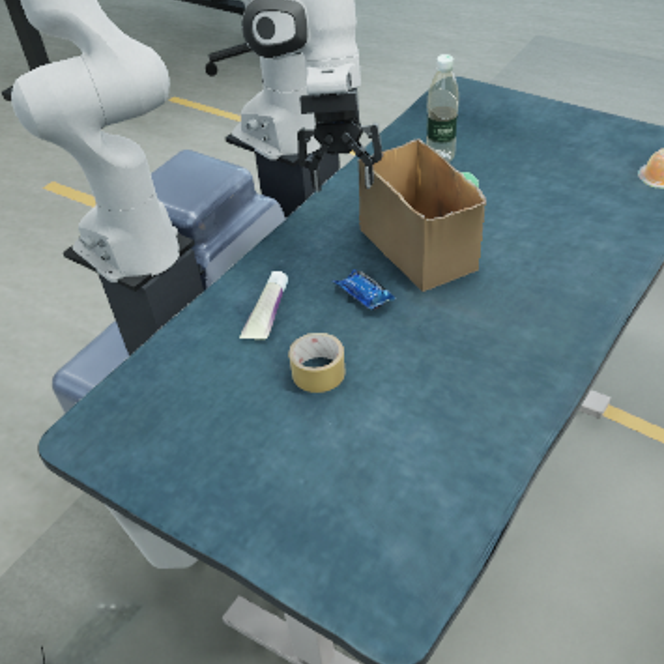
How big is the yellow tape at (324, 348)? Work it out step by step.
Physical size: about 8.7 cm
Edges: (290, 362), (343, 362)
Apparent size = 343 - 290 = 53 px
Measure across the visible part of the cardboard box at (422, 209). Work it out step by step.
Physical size: about 20.9 cm
Edges: (381, 251), (461, 172)
Apparent size = sqrt((461 - 381)^2 + (251 - 172)^2) = 112 px
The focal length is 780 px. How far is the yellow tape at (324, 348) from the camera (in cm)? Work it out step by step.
Distance from the camera = focal length * physical size / apparent size = 780 * 8.7 / 53 = 128.0 cm
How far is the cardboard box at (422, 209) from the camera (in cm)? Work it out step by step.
Distance from the camera = focal length * physical size / apparent size = 780 * 20.9 / 112 = 145.6 cm
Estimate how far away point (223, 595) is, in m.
1.903
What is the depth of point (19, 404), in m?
2.340
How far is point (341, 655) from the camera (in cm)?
176.1
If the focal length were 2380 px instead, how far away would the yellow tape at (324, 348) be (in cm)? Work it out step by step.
Distance from the camera = focal length * physical size / apparent size = 2380 * 8.7 / 53 = 390.7 cm
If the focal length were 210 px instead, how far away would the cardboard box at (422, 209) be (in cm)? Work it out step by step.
Distance from the camera = focal length * physical size / apparent size = 210 * 20.9 / 112 = 39.2 cm
